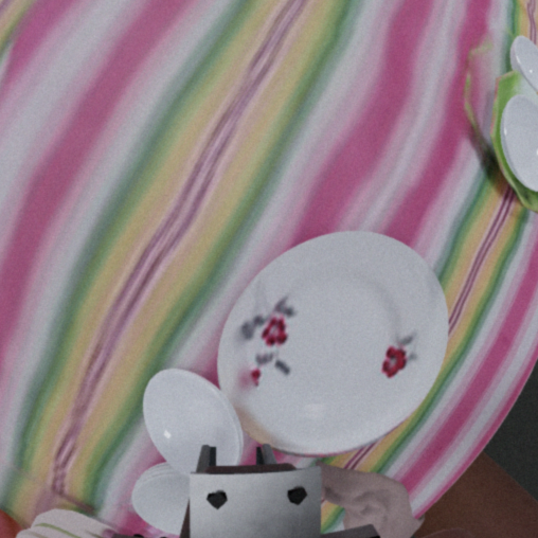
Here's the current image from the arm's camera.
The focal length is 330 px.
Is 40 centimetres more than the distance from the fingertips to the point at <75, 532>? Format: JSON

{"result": true}

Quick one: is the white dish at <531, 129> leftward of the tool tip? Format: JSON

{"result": false}

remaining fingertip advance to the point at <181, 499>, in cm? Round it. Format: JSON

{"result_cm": 6}

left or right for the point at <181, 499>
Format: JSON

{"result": "left"}

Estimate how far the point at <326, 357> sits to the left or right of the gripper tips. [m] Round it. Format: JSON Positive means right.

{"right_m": 0.06}

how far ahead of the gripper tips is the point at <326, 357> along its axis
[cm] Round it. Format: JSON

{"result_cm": 6}

